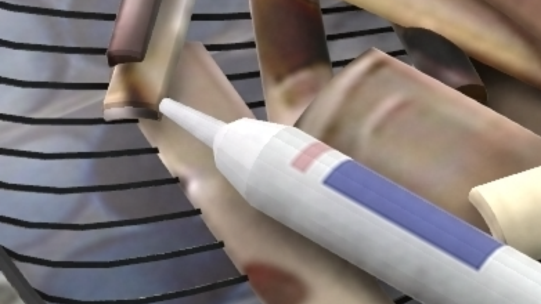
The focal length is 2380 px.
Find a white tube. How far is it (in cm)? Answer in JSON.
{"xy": [349, 192], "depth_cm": 46.1}
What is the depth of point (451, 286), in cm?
45.1
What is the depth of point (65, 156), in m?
0.487
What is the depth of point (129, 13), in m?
0.508
